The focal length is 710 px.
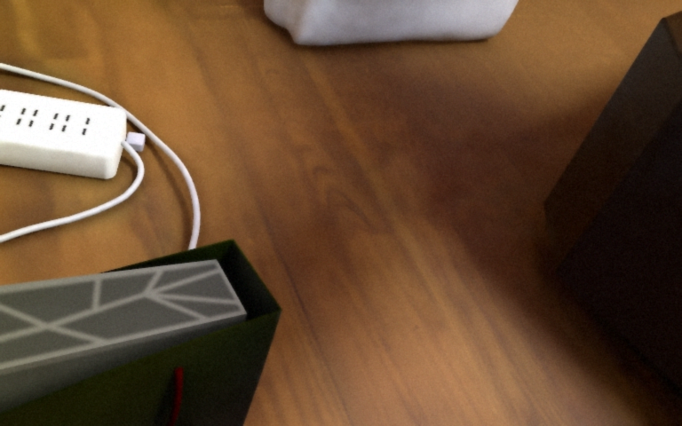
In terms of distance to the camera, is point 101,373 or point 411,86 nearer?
point 101,373

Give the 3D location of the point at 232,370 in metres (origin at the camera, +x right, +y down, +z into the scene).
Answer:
(-0.052, 0.075, 0.336)

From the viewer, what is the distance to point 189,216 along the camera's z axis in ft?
2.04

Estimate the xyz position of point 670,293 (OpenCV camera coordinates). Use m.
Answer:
(0.253, 0.062, 0.543)

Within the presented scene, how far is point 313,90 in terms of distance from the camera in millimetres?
784

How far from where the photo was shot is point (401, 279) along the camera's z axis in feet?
2.07

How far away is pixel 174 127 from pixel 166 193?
0.296 feet

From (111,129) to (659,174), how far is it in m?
0.45

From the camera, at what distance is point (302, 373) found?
54.3cm

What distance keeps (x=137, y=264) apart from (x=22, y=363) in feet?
0.24

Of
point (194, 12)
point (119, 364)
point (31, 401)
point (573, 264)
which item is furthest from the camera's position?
point (194, 12)

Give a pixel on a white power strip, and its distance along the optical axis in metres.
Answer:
(59,143), 0.602 metres

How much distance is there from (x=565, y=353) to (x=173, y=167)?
389mm

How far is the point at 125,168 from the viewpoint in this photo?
2.109 ft

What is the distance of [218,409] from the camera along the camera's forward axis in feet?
1.18

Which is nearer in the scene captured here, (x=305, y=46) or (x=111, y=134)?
(x=111, y=134)

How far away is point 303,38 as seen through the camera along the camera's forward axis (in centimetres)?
81.3

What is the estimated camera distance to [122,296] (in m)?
0.29
